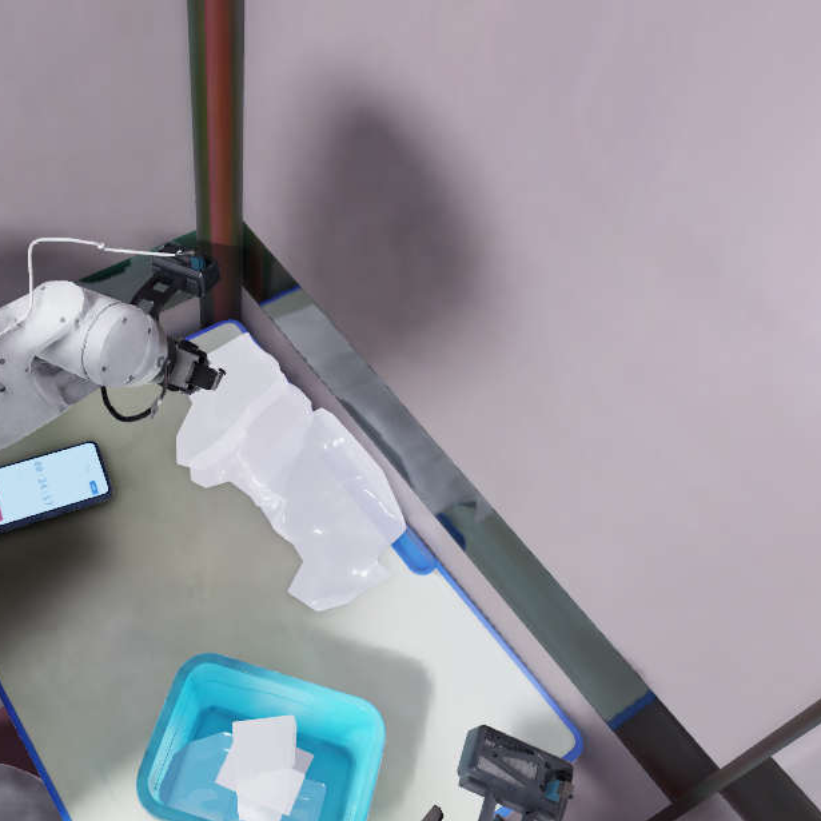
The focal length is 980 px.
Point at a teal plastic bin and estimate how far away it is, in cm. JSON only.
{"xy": [347, 737], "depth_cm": 91.2}
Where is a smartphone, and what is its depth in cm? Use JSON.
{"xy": [84, 481], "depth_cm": 108.4}
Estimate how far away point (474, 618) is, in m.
1.02
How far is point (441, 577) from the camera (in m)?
1.05
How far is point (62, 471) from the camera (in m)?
1.09
